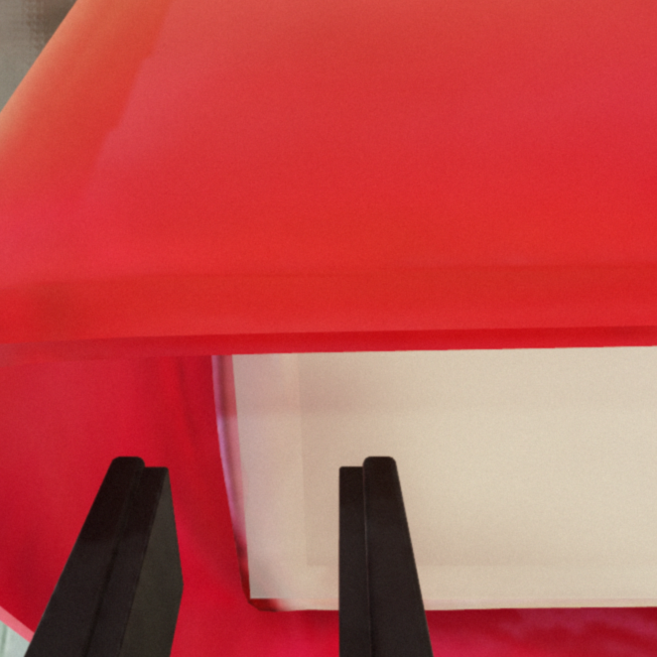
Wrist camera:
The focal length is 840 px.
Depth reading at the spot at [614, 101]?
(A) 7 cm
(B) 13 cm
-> A
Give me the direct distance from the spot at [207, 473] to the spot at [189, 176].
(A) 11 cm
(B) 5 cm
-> A
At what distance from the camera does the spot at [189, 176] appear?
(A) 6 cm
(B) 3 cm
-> A
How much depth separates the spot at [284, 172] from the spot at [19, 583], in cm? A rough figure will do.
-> 4 cm
